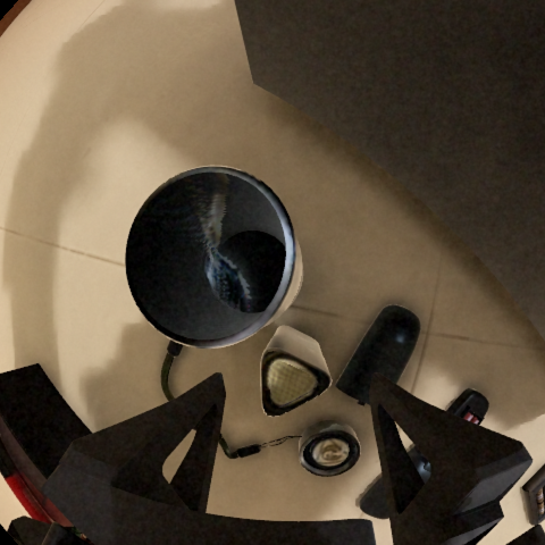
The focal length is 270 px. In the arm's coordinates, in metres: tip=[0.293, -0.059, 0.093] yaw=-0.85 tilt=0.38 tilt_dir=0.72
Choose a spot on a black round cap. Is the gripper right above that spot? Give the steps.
Black round cap: at (335, 442)
Where the gripper would land: (297, 380)
Error right in the image ≈ 0.028 m
Error up in the image ≈ -0.077 m
Image right, in the arm's axes = (cos(yaw), sin(yaw)) = (cos(-0.85), sin(-0.85)) = (0.660, -0.751)
Image up, in the arm's axes = (-sin(yaw), cos(yaw)) = (0.751, 0.660)
Move = error right · image right + error up · image up = 0.028 · (0.660, -0.751) + (-0.077) · (0.751, 0.660) = (-0.039, -0.072) m
Target = tip + move = (0.293, -0.059) + (-0.039, -0.072) = (0.254, -0.131) m
Length of the move = √((-0.039)² + (-0.072)²) = 0.082 m
Lined up (within 0.02 m)? 0.082 ≥ 0.02, so no
